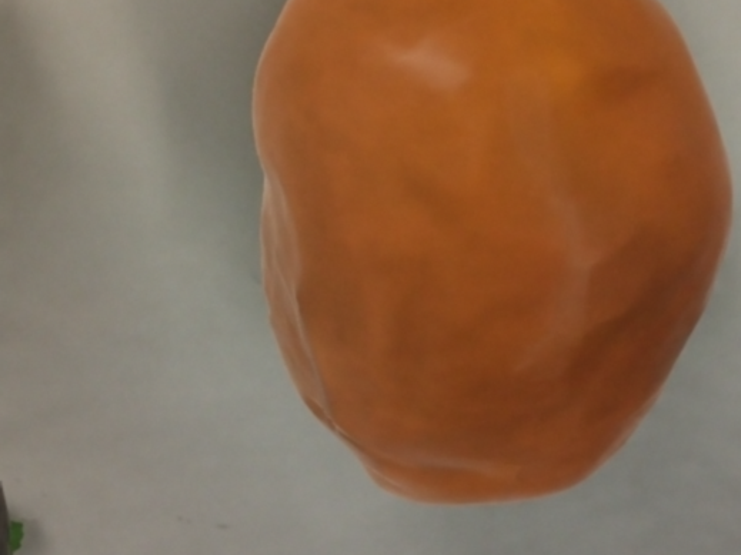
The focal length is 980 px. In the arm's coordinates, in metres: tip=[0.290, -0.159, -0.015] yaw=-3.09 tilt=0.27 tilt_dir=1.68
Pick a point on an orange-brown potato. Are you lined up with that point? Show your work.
Orange-brown potato: at (516, 133)
Spot straight below the gripper: (480, 288)
Gap right in the picture ≈ 0.004 m
Gap up in the picture ≈ 0.016 m
Picture right, in the arm's axes = (cos(yaw), sin(yaw)) = (cos(-3.09), sin(-3.09)) = (-0.999, -0.052)
Picture up, in the arm's axes = (-sin(yaw), cos(yaw)) = (0.052, -0.999)
Move = gap right × picture right + gap up × picture up = 0.004 × (-0.999, -0.052) + 0.016 × (0.052, -0.999) = (-0.003, -0.016) m
Target = tip + move = (0.290, -0.159) + (-0.003, -0.016) = (0.287, -0.175) m
Length of the move = √((-0.003)² + (-0.016)²) = 0.016 m
Lined up (within 0.02 m)? 0.016 < 0.02, so yes
